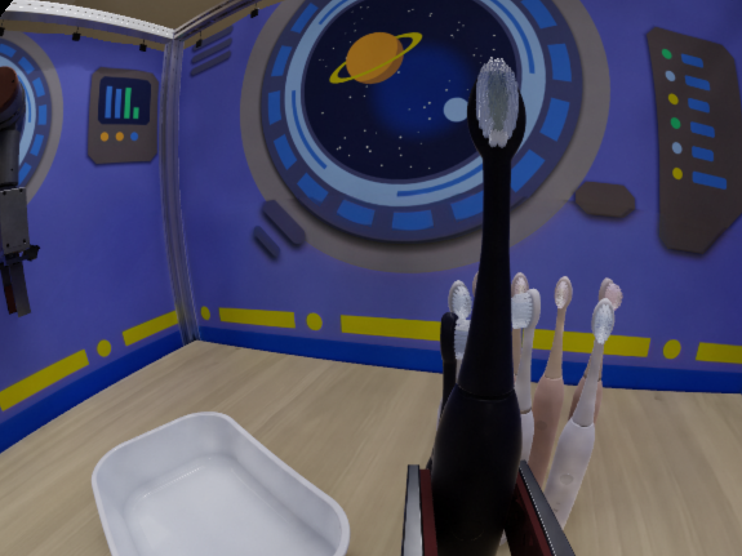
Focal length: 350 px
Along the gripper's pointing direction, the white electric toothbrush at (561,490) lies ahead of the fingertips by 73 mm.
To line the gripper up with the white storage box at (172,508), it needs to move 244 mm to the left.
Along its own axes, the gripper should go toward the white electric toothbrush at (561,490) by 84 mm to the right and 81 mm down.
